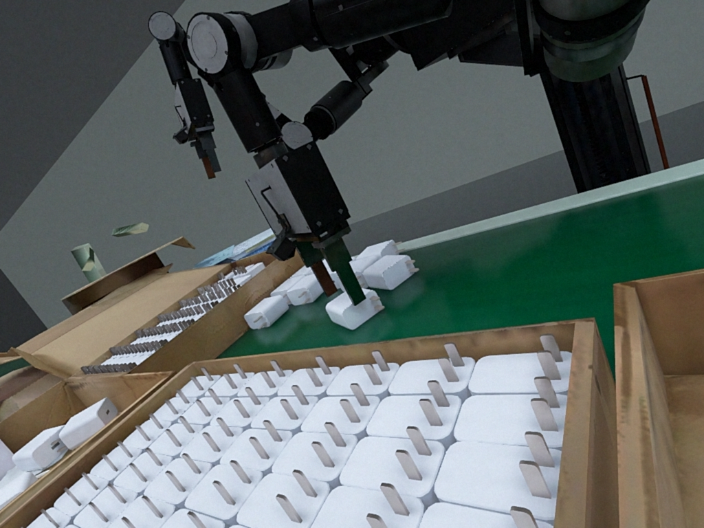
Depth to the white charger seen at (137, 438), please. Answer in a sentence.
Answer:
In this image, the depth of the white charger seen at (137, 438) is roughly 33.4 centimetres.
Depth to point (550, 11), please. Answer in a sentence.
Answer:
In this image, the depth of point (550, 11) is roughly 31.7 centimetres.
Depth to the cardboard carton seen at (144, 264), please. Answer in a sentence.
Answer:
In this image, the depth of the cardboard carton seen at (144, 264) is roughly 112.0 centimetres.
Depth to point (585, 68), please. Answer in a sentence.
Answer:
In this image, the depth of point (585, 68) is roughly 36.2 centimetres.
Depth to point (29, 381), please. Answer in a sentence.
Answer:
In this image, the depth of point (29, 381) is roughly 72.7 centimetres.
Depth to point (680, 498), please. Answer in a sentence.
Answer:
In this image, the depth of point (680, 498) is roughly 15.5 centimetres.
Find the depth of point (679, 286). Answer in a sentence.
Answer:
The picture puts point (679, 286) at a depth of 18.8 centimetres.
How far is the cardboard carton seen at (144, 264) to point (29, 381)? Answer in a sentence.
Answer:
The Euclidean distance from the cardboard carton seen at (144, 264) to point (29, 381) measures 45.0 centimetres.
